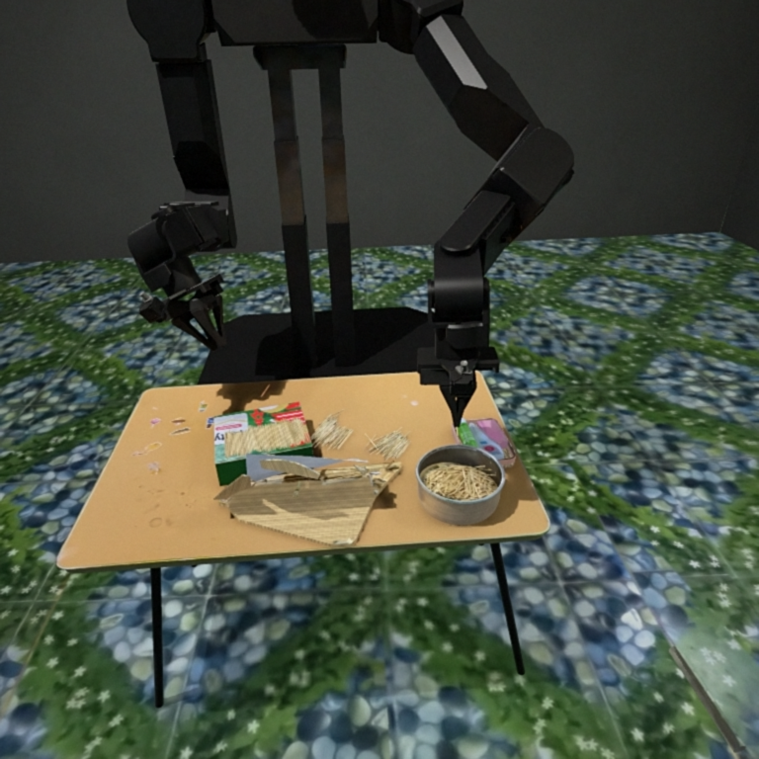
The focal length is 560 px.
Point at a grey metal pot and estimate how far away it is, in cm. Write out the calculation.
Location: (445, 453)
Edges: (418, 484), (503, 484)
Span in the image = 503 - 418 = 85 px
True span: about 10.9 cm
Distance from the camera = focal length * true span / span in the image = 560 * 10.9 / 85 = 71.8 cm
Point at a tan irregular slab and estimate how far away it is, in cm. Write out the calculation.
Location: (291, 500)
Edges: (216, 495), (372, 504)
Span in the image = sqrt((372 - 216)^2 + (504 - 495)^2) = 156 px
True span: about 20.2 cm
Distance from the camera = focal length * true span / span in the image = 560 * 20.2 / 156 = 72.5 cm
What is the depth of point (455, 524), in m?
0.724
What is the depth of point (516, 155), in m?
0.780
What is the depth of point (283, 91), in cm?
106.6
